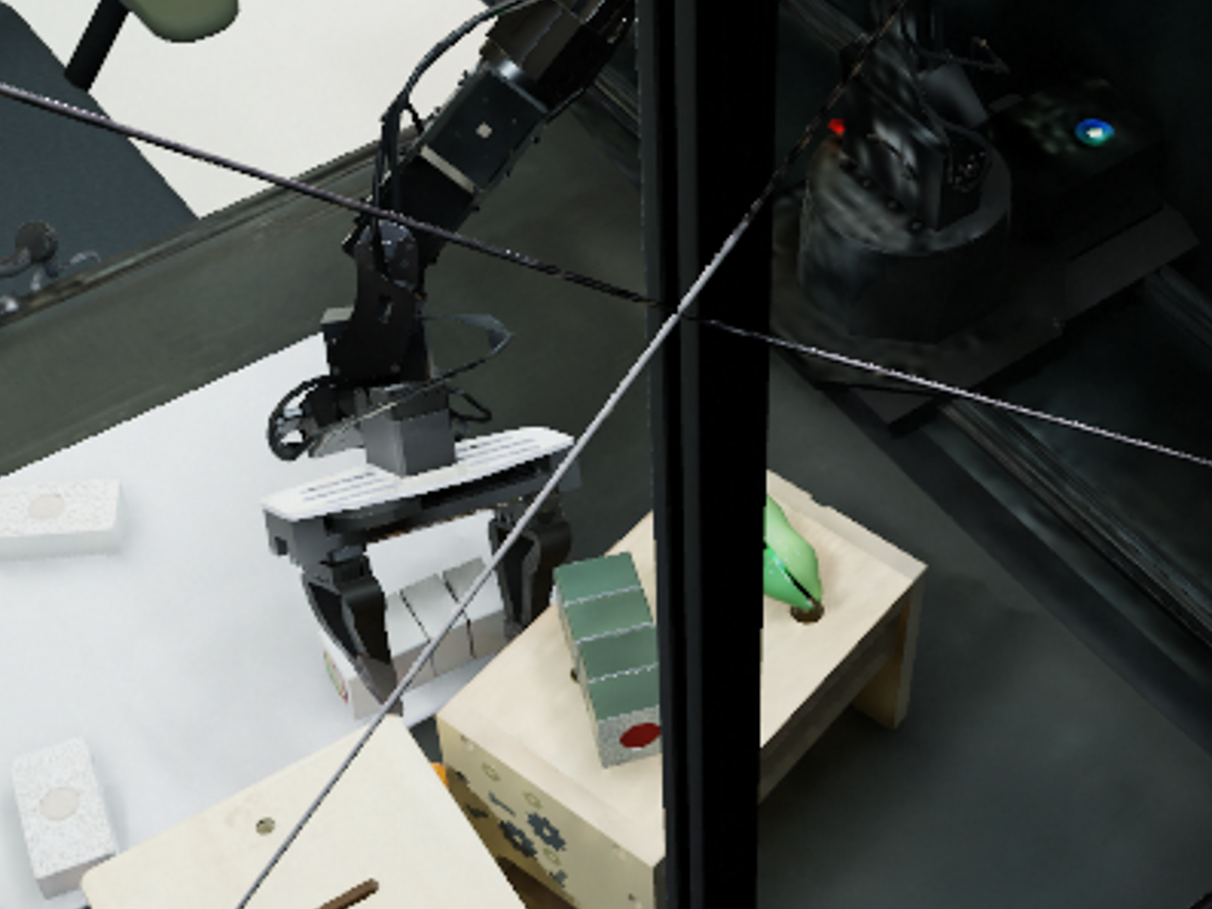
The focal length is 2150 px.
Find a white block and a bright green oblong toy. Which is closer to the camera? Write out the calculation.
White block: at (77, 504), depth ≈ 116.1 cm
Bright green oblong toy: at (804, 553), depth ≈ 101.3 cm
Compare the depths: 101.3 < 116.1
Closer to the camera: bright green oblong toy
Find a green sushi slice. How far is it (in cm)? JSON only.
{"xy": [615, 660], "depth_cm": 95.2}
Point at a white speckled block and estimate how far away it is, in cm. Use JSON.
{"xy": [56, 779], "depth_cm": 104.4}
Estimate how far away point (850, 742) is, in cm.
112.2
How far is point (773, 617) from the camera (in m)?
1.020
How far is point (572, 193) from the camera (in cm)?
140.2
